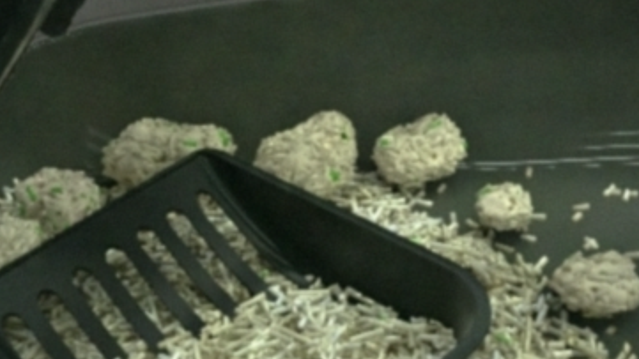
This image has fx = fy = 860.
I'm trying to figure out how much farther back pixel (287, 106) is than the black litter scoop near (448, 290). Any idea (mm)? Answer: About 108 millimetres
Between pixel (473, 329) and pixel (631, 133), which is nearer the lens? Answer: Pixel (473, 329)
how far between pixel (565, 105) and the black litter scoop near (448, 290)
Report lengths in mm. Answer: About 116 millimetres
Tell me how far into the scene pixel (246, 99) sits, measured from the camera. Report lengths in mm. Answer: About 335 millimetres
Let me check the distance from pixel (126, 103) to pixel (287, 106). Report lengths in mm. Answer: About 65 millimetres
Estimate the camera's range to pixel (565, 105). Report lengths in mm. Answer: About 312 millimetres
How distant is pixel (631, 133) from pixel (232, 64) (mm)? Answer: About 145 millimetres
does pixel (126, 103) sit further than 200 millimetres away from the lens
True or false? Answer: True
